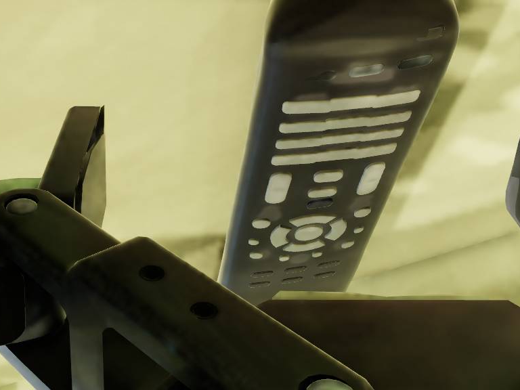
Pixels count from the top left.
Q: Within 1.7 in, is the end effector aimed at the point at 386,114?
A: yes
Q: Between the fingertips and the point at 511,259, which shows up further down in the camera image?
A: the point at 511,259
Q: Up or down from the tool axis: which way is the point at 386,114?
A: down
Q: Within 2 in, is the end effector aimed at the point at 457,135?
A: no
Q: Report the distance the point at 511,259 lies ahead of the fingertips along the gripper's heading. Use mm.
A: 133 mm
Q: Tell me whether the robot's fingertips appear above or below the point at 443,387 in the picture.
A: above
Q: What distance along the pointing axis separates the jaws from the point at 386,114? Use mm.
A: 35 mm
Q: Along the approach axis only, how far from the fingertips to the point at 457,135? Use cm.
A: 9.6 cm
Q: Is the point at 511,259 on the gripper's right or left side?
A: right
